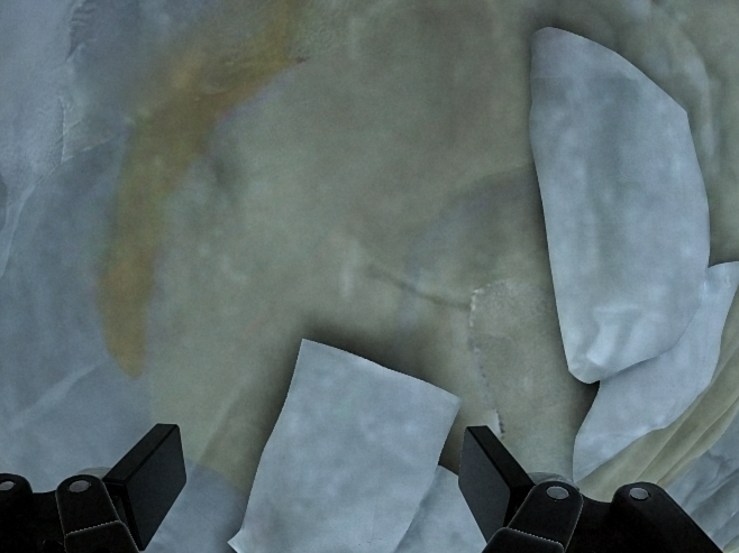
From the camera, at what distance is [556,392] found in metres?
0.160

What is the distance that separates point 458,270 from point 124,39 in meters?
0.155

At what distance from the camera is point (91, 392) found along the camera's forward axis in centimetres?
14.0

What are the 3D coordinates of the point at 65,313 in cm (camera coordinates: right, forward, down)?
(-11.4, 12.6, 1.2)

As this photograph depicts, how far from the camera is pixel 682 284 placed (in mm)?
117

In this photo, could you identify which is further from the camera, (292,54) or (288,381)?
(288,381)

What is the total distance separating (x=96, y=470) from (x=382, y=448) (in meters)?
0.091

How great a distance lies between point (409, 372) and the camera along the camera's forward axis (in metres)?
0.160

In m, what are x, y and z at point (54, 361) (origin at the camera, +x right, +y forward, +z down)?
(-0.128, 0.132, 0.033)

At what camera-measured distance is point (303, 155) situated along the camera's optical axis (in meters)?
0.133

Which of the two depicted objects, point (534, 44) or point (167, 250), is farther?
point (167, 250)

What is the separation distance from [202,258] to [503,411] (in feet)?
0.453

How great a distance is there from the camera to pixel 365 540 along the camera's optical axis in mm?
146

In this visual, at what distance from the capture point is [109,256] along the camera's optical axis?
13.1cm

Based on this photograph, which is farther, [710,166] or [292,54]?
[710,166]

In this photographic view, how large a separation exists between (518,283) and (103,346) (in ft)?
0.535

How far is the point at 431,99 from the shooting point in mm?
121

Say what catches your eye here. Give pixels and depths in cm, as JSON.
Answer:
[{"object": "white napkin", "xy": [617, 145], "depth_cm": 11.3}]
